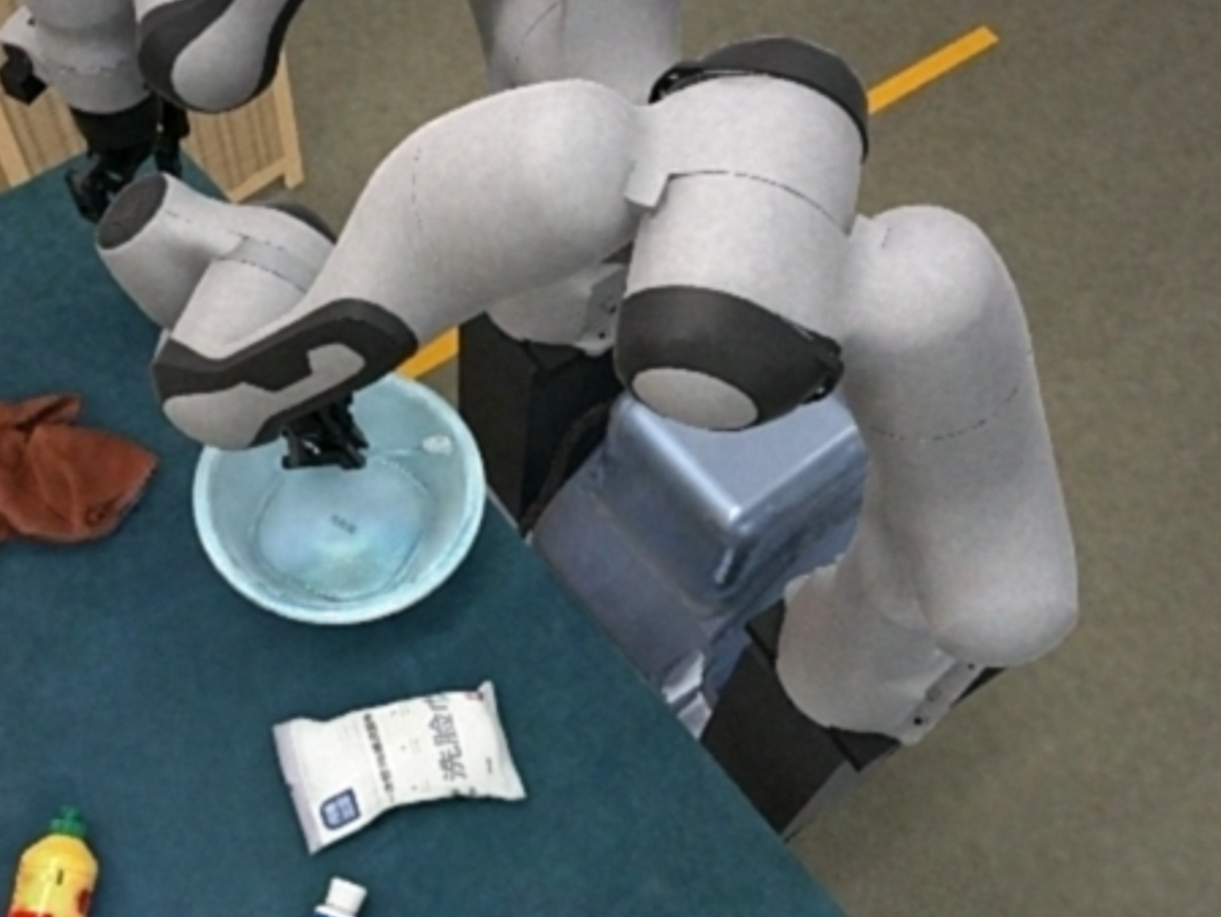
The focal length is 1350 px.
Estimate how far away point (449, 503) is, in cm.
128.5
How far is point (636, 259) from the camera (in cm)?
71.0
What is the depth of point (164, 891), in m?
1.150
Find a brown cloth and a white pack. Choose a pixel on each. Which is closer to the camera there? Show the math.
Brown cloth: pixel (6, 465), depth ≈ 128.4 cm
White pack: pixel (332, 804), depth ≈ 116.1 cm
Compare the depths: 116.1 < 128.4
Answer: white pack
